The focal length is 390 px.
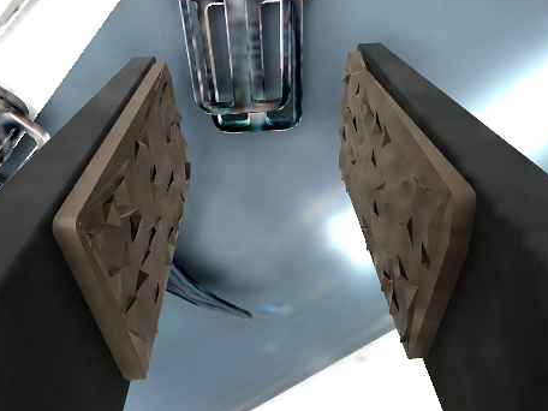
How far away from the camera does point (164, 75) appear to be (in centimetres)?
6.6

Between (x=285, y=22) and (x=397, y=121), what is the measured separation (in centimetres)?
3.6

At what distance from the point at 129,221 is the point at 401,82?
3.9cm

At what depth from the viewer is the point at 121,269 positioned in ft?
0.136

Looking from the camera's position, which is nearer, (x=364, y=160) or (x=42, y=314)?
(x=42, y=314)

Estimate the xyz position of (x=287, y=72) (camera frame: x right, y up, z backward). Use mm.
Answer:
(3, 26, -76)

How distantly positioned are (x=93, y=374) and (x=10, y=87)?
0.225ft

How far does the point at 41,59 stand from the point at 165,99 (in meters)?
0.035

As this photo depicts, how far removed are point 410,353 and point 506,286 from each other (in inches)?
0.81

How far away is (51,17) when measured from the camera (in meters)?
0.073

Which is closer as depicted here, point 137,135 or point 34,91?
point 137,135

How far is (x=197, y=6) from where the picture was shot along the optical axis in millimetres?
70

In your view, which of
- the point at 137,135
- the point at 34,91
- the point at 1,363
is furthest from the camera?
the point at 34,91

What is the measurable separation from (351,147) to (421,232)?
0.032 m

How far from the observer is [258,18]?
0.072m

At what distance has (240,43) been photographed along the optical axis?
0.236 feet

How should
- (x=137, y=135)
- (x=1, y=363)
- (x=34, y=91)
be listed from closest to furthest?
(x=1, y=363) < (x=137, y=135) < (x=34, y=91)

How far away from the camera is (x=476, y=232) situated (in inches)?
1.32

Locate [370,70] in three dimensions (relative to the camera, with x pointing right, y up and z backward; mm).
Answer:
(15, 22, -62)

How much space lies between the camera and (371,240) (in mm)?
59

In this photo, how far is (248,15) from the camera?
71 millimetres

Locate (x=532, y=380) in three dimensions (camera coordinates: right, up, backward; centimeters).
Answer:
(1.8, -1.2, -2.7)

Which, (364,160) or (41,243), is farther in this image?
(364,160)
